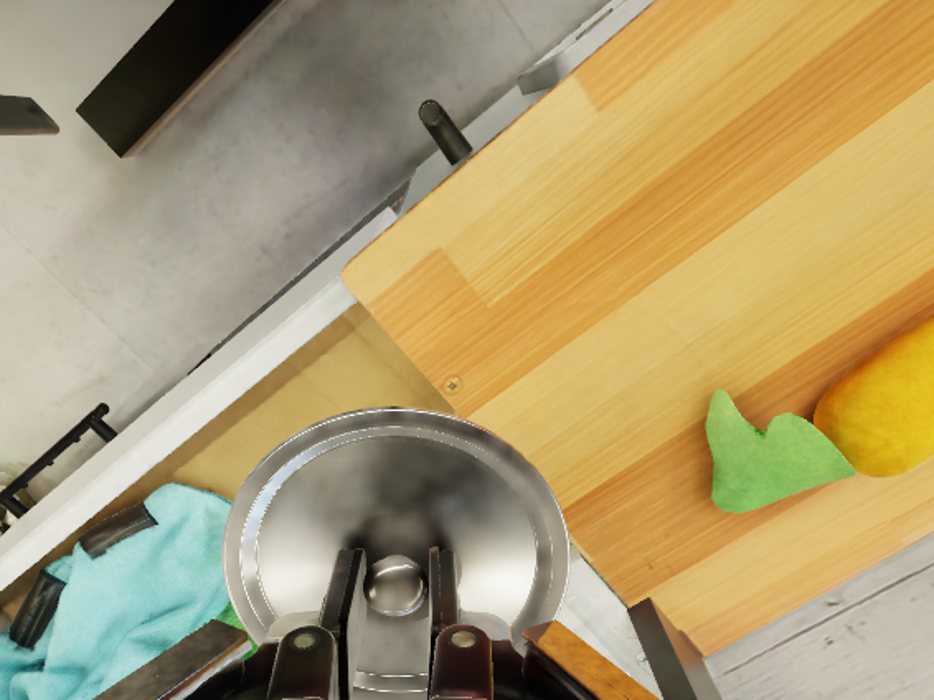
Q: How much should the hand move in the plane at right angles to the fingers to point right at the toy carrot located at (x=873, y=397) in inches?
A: Roughly 6.6 inches right and 1.4 inches up.
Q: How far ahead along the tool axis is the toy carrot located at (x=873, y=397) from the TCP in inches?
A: I'd say 2.4 inches.
